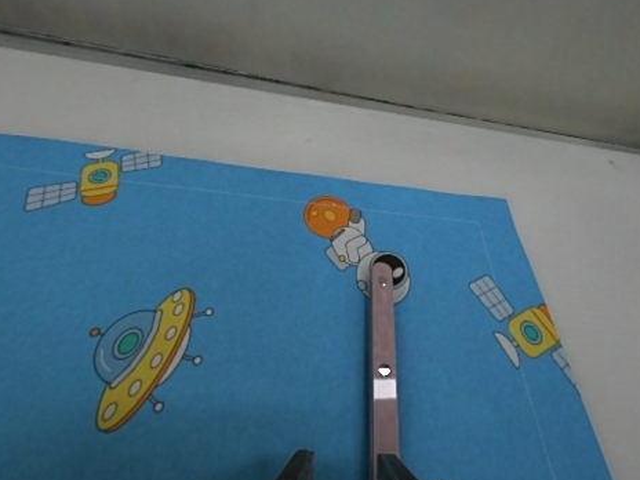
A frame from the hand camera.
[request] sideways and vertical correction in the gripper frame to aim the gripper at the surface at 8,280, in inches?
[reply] left by 6.5 inches / up by 1.2 inches
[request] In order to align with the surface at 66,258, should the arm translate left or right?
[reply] left
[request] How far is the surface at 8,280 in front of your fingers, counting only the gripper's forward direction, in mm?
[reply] around 53 millimetres
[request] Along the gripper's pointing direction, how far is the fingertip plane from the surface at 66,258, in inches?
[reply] around 2.6 inches
